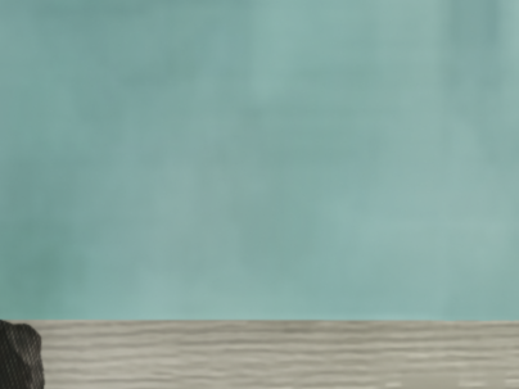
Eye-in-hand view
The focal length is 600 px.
1. Which way is the spot at pixel column 176, row 357 from the hand, and how far along each of the hand's axes?
33 millimeters left, 24 millimeters down and 23 millimeters forward
